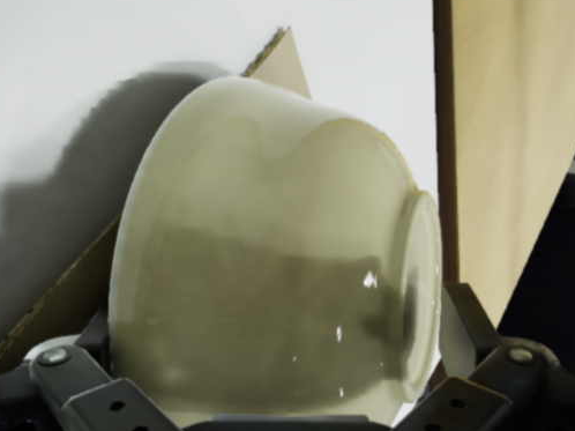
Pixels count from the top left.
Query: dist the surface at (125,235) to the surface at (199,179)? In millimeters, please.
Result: Roughly 22 millimeters
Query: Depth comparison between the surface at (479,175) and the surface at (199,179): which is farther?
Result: The surface at (479,175)
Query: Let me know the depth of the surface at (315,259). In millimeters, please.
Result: Roughly 146 millimeters
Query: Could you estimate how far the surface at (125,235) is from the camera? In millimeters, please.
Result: Roughly 149 millimeters
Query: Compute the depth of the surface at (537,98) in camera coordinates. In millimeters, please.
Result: Roughly 662 millimeters
